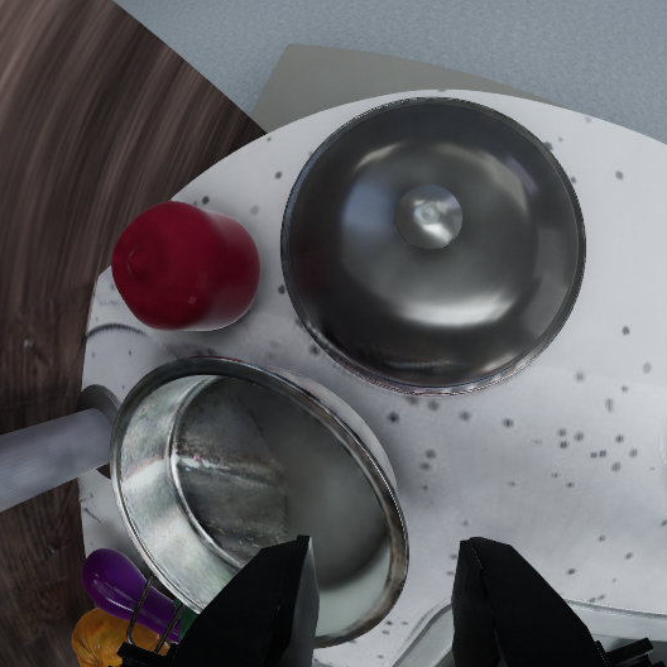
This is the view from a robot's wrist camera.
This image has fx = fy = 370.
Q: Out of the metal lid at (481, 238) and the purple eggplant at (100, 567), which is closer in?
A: The metal lid.
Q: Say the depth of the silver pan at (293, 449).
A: 117 mm.
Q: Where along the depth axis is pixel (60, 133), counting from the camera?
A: 97 mm.
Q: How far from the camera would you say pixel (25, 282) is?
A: 108 mm.
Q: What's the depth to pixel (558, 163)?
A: 89 mm.
